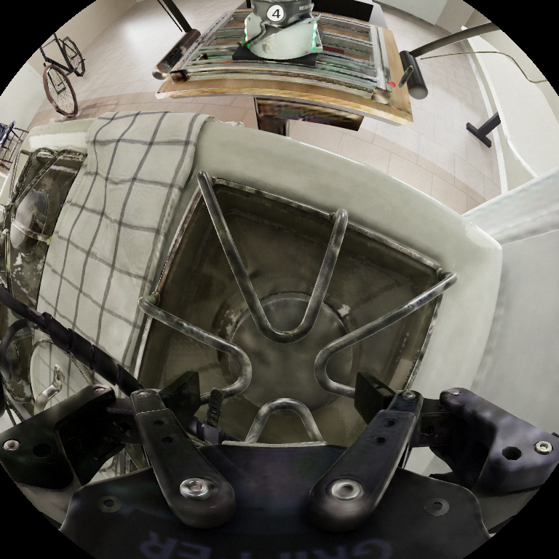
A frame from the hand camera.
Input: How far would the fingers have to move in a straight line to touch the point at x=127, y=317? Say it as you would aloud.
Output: one hundred thirty millimetres
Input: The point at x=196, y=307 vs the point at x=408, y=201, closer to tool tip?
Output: the point at x=196, y=307
